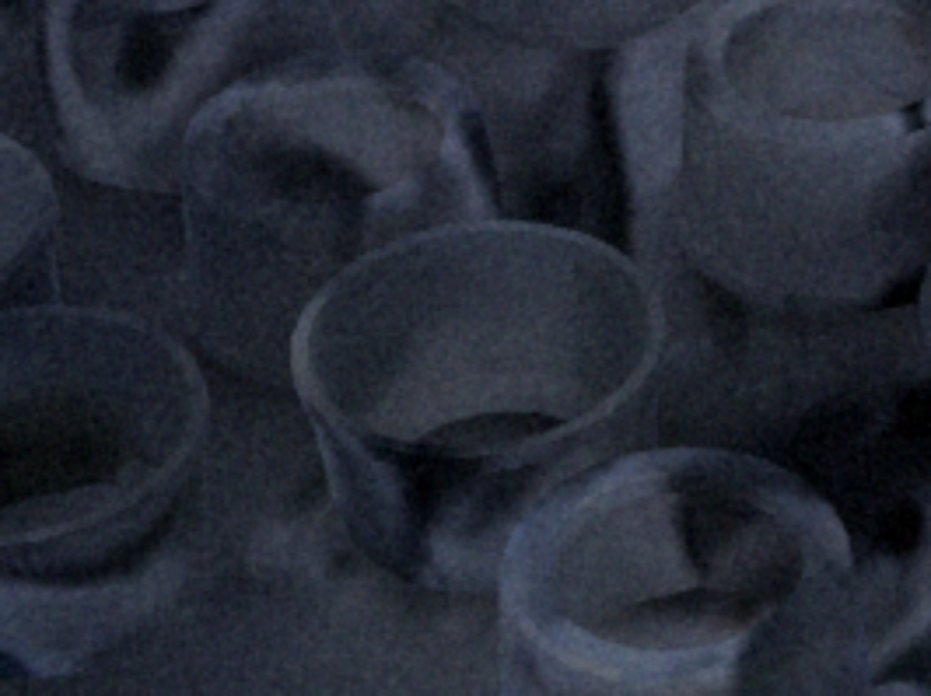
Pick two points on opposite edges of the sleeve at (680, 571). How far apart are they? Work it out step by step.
Real size ≈ 4.6 cm
Opposite edges: (497, 571), (853, 571)
Size in the image = 853 − 497 = 356 px
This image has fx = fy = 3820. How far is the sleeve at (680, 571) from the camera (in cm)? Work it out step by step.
Distance = focal length × real size ÷ size in the image = 3820 × 4.6 ÷ 356 = 49.4 cm
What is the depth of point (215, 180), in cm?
56.8
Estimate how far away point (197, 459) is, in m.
0.537
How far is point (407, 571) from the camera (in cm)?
53.6
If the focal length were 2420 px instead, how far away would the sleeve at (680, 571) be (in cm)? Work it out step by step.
Distance = focal length × real size ÷ size in the image = 2420 × 4.6 ÷ 356 = 31.3 cm
